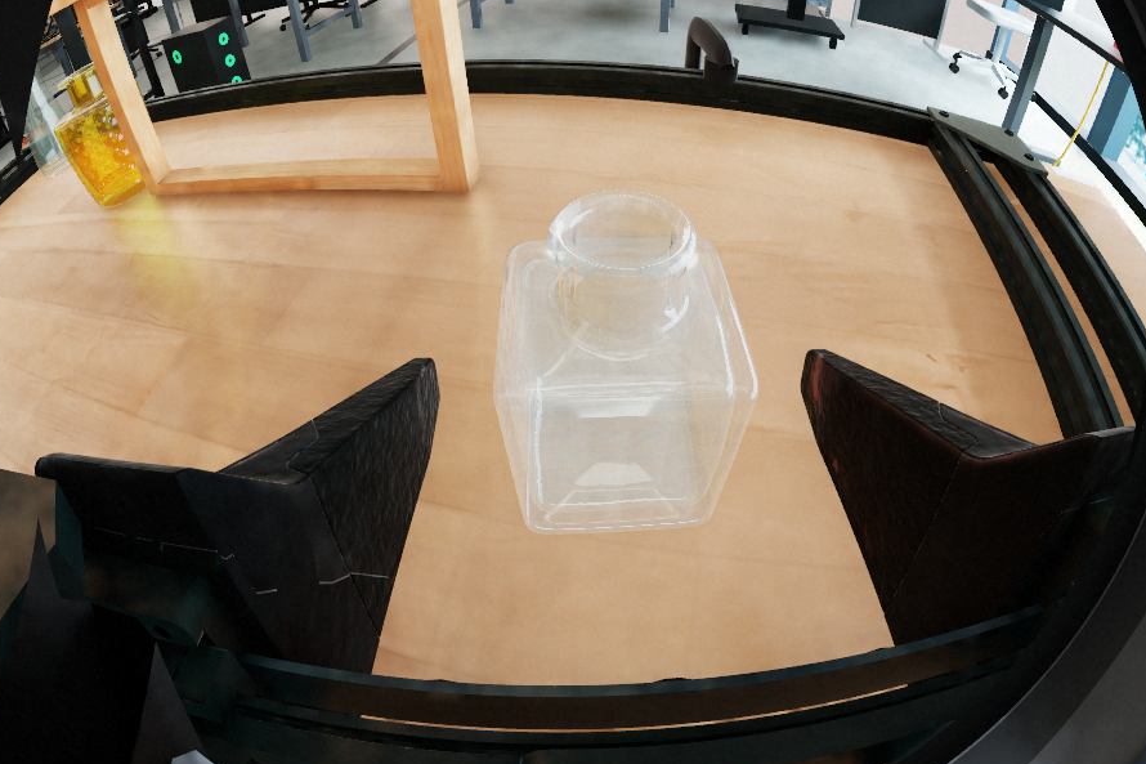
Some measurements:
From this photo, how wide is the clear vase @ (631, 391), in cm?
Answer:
Around 5.2 cm.
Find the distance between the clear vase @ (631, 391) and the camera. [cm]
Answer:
Around 10.5 cm.
